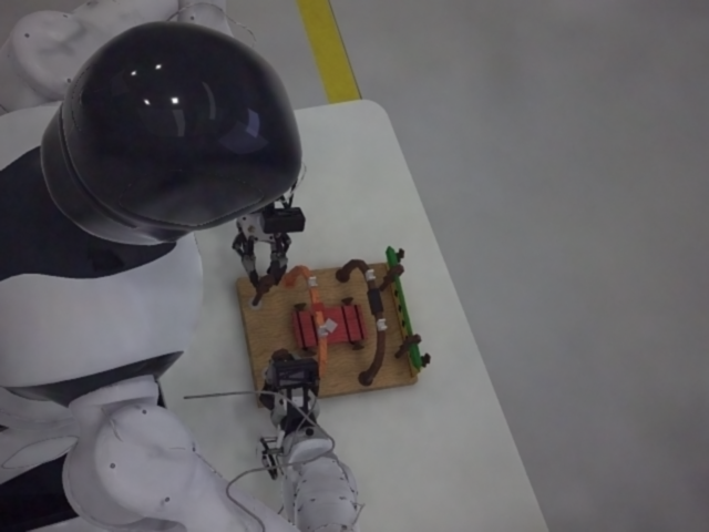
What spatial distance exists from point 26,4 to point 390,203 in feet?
4.44

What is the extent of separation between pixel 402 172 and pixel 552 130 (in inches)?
44.84

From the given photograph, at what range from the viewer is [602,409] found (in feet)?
8.58

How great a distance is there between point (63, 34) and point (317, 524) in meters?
0.69

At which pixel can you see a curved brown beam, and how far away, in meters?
[379,316], 1.621 meters

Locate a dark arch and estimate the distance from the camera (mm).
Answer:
(352, 264), 1710 mm

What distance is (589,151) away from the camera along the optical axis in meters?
2.94

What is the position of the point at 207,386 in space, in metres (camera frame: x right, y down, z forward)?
(-0.256, 0.209, 1.669)

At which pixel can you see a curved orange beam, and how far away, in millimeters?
[288, 280], 1736 millimeters

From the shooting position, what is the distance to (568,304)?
2716mm

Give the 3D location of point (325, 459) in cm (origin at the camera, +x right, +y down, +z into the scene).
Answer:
(-4.3, 28.6, 142.0)

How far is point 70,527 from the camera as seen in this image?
1807 millimetres

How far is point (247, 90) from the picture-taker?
0.80m

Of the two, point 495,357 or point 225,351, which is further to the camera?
point 495,357

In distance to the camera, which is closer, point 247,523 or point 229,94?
point 229,94

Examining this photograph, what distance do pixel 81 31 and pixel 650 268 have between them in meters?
2.09

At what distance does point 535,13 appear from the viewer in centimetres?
310.4

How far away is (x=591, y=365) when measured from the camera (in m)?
2.66

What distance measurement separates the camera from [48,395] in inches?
39.95

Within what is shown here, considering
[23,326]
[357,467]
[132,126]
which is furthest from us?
[357,467]
